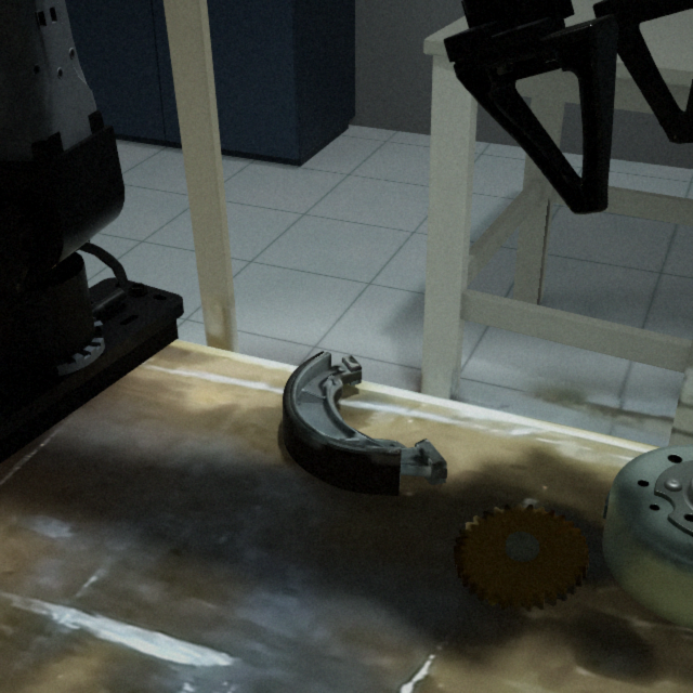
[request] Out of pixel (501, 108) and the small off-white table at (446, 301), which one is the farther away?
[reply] the small off-white table at (446, 301)
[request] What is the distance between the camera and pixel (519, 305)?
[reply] 166.0 cm
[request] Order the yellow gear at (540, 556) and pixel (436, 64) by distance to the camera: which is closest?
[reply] the yellow gear at (540, 556)
